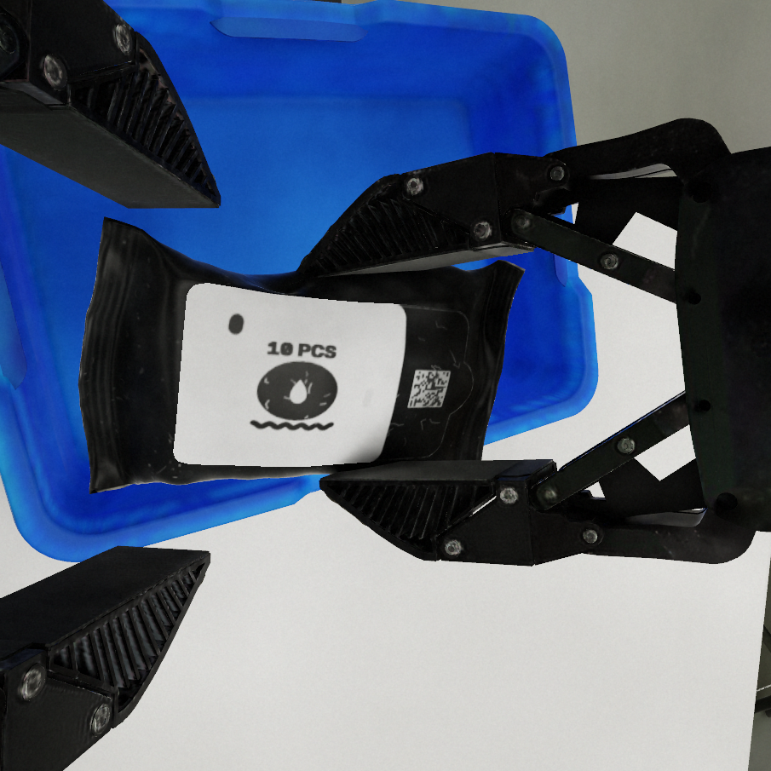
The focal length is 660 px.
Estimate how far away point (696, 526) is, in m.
0.162
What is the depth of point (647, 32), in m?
1.524
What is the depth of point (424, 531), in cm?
19.3
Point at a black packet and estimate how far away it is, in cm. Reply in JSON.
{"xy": [163, 376], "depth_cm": 17.6}
